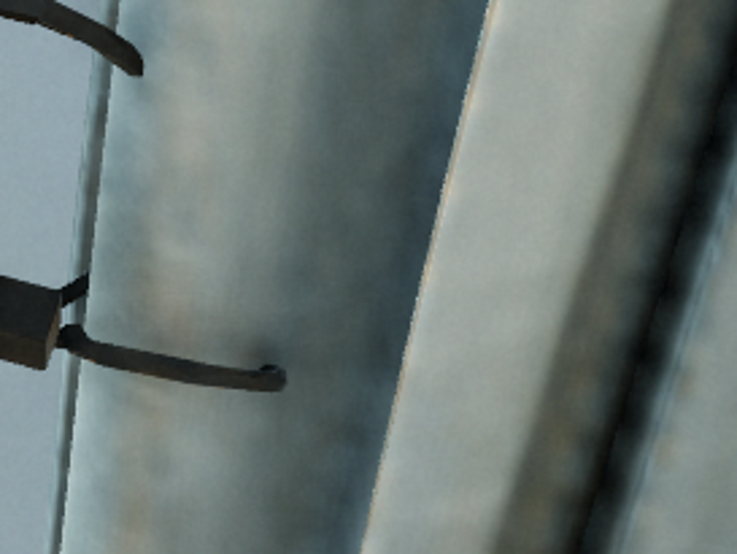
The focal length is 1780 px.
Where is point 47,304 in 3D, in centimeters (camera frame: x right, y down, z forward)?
(-7.2, 0.6, 39.9)

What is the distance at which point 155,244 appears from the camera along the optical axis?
0.409 metres

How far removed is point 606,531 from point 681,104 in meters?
0.147

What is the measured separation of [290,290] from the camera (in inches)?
17.06

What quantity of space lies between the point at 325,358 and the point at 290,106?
86 millimetres

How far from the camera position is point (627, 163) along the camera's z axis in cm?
37.9

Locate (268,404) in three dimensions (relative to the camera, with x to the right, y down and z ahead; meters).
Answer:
(-0.026, 0.032, 0.458)

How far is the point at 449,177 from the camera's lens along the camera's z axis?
35.5cm

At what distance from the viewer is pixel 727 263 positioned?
0.388 metres

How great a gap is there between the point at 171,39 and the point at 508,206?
7.9 centimetres

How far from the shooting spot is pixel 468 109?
345mm

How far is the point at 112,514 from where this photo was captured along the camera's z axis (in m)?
0.470

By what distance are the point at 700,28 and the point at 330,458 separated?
0.170 m

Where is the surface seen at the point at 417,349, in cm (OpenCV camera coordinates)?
(1.0, 1.6, 38.8)

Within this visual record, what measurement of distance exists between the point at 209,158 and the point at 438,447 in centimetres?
8.6

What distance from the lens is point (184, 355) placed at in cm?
43.3

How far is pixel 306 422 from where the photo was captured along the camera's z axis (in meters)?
0.469
